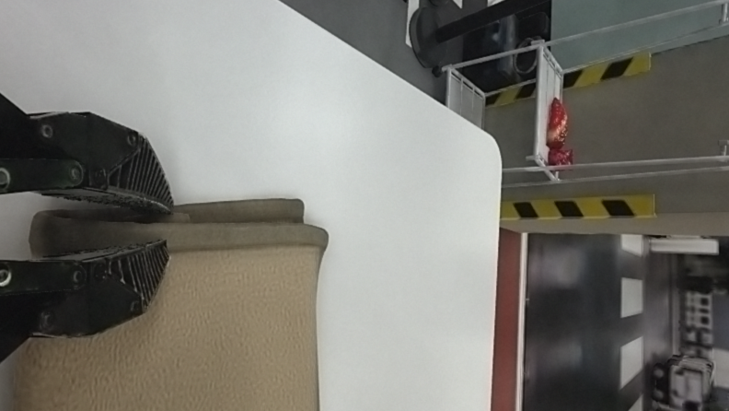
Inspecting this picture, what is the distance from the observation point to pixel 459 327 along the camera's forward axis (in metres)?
0.426

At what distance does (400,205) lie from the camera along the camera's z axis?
0.354m

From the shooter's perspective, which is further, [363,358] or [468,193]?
[468,193]

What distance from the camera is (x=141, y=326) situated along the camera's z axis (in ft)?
0.562

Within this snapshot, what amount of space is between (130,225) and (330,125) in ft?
0.555

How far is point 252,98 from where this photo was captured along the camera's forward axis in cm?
24.0

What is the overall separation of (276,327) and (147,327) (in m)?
0.078

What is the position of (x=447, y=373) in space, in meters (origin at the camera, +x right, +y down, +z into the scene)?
(0.086, 0.177, 0.405)

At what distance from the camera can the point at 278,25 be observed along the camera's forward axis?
257 mm

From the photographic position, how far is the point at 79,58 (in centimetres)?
16.9

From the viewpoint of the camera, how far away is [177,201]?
20.1cm

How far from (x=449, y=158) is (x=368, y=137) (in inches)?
5.16

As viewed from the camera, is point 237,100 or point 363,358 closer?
point 237,100

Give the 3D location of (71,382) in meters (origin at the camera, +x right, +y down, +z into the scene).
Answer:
(-0.124, 0.075, 0.148)

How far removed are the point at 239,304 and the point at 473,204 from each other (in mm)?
319

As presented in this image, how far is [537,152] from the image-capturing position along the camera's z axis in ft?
5.419

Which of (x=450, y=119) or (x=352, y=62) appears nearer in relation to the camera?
(x=352, y=62)
